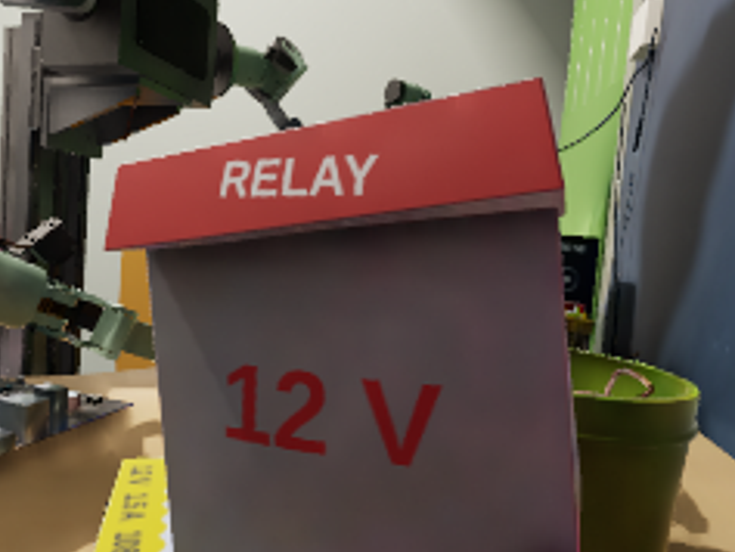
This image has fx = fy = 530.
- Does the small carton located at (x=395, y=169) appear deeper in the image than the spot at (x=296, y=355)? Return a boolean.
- false
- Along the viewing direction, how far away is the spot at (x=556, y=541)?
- 12.6 cm
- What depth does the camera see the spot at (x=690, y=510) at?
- 37.1 cm
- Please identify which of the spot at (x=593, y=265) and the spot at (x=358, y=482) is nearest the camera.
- the spot at (x=358, y=482)
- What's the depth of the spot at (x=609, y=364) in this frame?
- 31.5 cm
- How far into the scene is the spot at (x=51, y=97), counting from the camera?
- 96.3 cm
